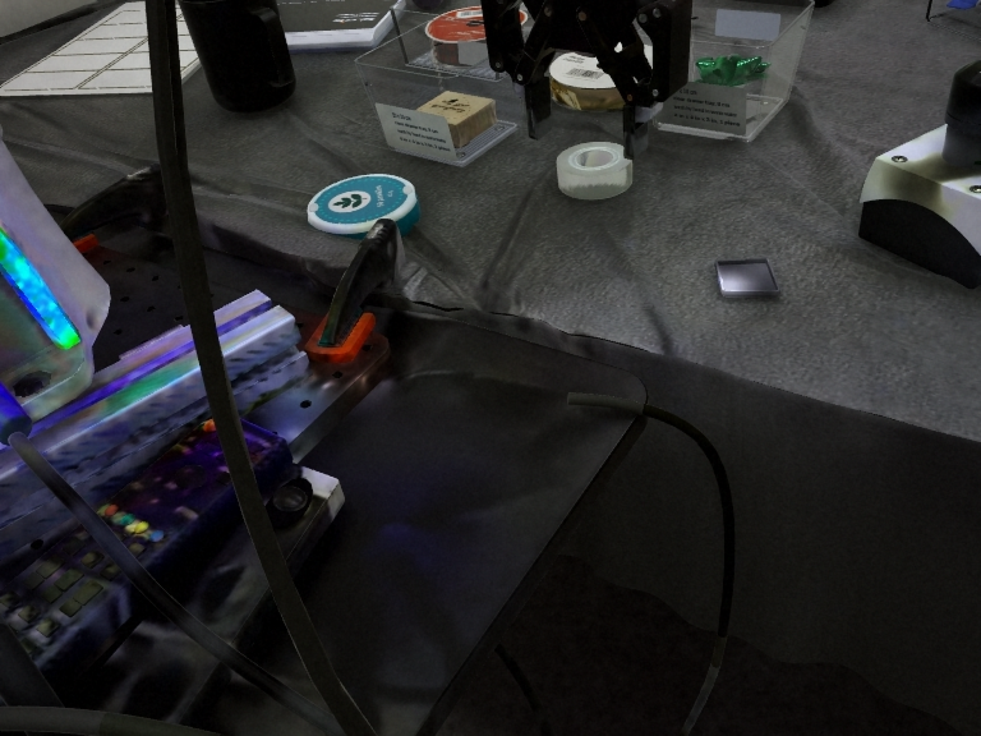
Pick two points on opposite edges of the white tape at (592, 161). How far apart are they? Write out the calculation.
Physical size ≈ 5.2 cm
Edges: (556, 170), (632, 170)
Apparent size = 632 - 556 = 76 px
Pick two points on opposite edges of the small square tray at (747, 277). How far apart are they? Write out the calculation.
Physical size ≈ 3.3 cm
Edges: (717, 277), (776, 277)
Apparent size = 776 - 717 = 59 px
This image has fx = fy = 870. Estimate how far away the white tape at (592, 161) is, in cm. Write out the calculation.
Distance = focal length × physical size / apparent size = 870 × 5.2 / 76 = 59.5 cm
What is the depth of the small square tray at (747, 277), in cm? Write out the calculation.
Distance = focal length × physical size / apparent size = 870 × 3.3 / 59 = 48.7 cm
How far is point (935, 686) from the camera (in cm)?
52.1
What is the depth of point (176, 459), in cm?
40.0
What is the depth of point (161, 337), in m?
0.438
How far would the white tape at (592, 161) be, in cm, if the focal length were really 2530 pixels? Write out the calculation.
Distance = focal length × physical size / apparent size = 2530 × 5.2 / 76 = 173.1 cm
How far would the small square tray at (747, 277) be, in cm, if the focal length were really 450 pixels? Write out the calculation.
Distance = focal length × physical size / apparent size = 450 × 3.3 / 59 = 25.2 cm
